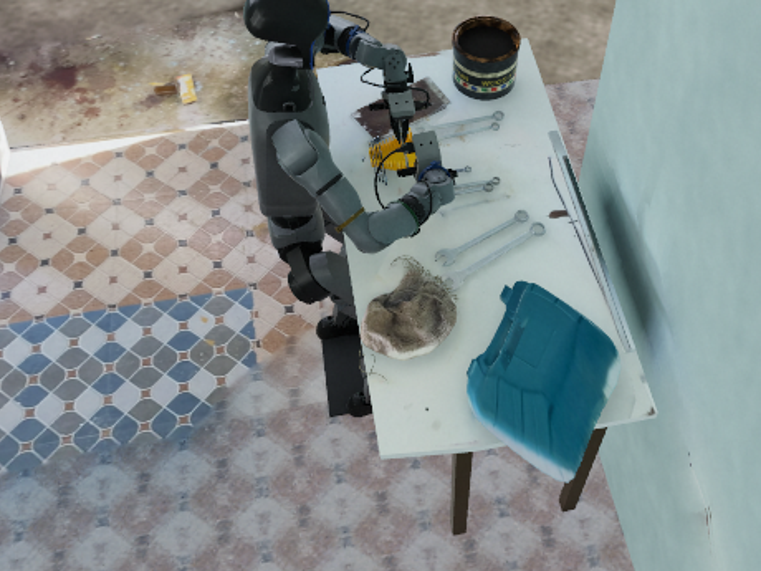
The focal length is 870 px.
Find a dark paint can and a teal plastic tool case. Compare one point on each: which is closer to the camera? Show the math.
Dark paint can: pixel (483, 63), depth ≈ 190.0 cm
Teal plastic tool case: pixel (538, 381), depth ≈ 152.4 cm
Compare the depths: 152.4 < 190.0
Answer: teal plastic tool case
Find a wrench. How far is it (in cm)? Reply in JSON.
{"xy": [455, 275], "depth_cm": 172.8}
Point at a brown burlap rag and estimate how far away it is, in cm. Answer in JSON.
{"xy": [424, 328], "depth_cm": 162.8}
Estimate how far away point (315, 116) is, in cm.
155.8
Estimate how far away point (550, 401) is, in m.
1.516
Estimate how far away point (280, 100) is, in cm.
153.0
